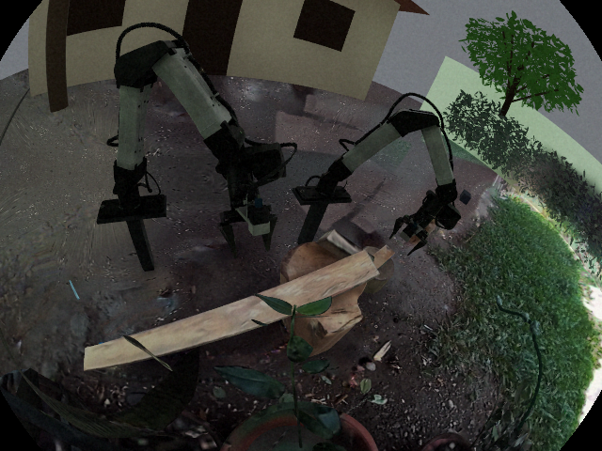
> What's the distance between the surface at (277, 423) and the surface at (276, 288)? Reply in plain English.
I'd say 28.8 centimetres.
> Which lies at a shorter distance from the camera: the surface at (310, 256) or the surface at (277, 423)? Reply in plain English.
Going with the surface at (277, 423).
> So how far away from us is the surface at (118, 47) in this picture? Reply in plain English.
25.5 centimetres or so.
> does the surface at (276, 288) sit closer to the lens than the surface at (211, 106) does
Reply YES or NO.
NO.
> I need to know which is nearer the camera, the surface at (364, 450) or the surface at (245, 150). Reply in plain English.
Looks like the surface at (364, 450).
